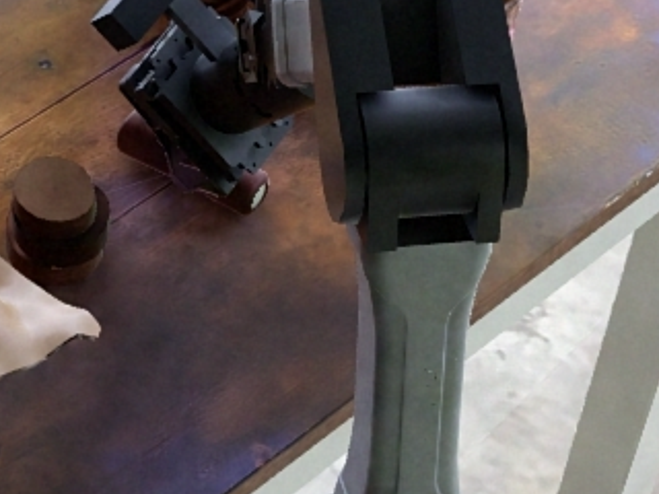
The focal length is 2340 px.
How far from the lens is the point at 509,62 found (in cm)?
112.0

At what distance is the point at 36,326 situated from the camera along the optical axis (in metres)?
1.307

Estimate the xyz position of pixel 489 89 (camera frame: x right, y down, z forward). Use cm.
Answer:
(7.6, -7.5, 112.1)

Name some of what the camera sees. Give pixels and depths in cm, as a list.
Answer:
- wooden disc (25,264): 152.3 cm

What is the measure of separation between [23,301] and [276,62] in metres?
0.198

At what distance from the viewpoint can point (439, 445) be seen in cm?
119.4

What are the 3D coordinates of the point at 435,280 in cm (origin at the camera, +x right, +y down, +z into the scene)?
(5.2, 1.7, 113.7)

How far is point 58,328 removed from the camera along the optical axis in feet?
4.274

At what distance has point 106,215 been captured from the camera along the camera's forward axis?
1526 millimetres

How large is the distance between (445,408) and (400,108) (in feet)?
0.553

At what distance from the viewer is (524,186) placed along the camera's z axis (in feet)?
3.659

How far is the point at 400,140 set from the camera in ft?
3.599

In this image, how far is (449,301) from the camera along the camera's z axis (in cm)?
114.5
